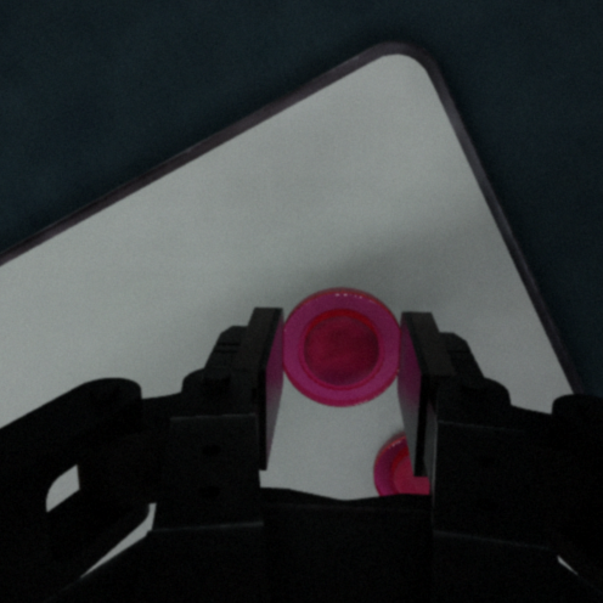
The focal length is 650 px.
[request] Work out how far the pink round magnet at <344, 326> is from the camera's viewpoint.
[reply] 15.3 cm.
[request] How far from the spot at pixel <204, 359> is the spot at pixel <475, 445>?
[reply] 12.4 cm.
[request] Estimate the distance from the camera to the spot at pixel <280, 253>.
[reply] 18.7 cm.
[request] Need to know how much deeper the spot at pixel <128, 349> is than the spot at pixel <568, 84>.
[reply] 2.6 cm.
